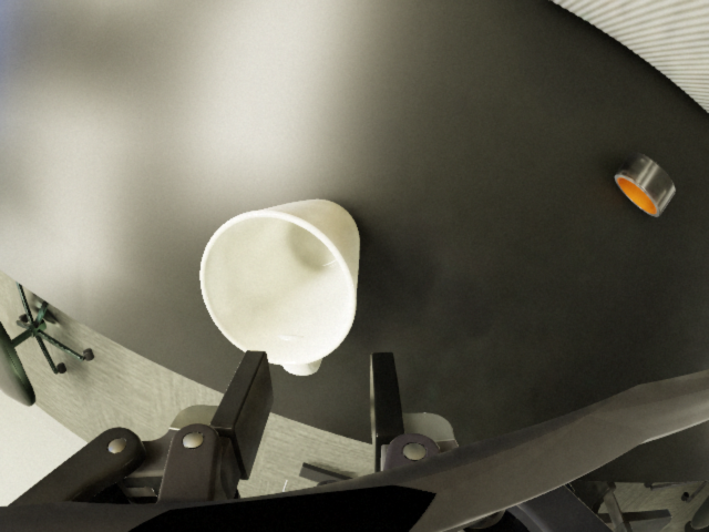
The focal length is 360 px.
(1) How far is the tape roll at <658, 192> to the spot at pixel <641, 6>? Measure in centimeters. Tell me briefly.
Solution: About 12.3 cm.
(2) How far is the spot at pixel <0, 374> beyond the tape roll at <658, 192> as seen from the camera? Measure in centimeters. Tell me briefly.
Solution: Close to 80.0 cm.
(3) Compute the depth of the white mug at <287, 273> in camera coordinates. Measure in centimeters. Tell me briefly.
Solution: The camera is 25.7 cm from the white mug at <287, 273>.
